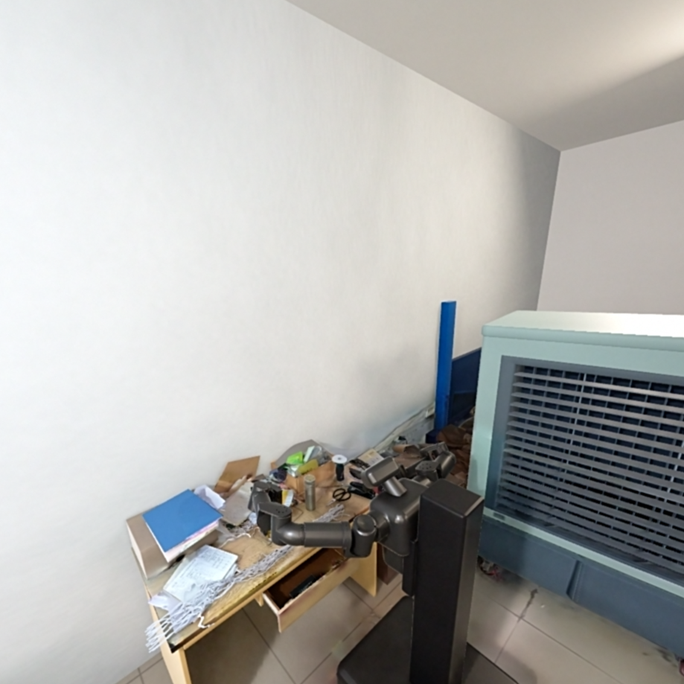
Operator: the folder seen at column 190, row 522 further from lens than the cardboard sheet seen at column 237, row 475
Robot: no
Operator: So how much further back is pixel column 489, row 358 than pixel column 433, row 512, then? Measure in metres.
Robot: roughly 0.81 meters
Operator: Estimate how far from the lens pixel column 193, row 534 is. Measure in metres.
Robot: roughly 1.27 meters
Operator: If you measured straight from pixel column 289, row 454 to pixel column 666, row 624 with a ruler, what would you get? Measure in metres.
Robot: roughly 1.98 meters
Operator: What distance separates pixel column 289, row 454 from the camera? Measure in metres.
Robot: roughly 2.00 meters
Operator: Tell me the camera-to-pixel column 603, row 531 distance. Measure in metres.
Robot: roughly 1.72 meters
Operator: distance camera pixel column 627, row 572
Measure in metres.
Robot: roughly 1.71 meters
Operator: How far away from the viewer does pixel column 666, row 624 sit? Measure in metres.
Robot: roughly 1.67 meters
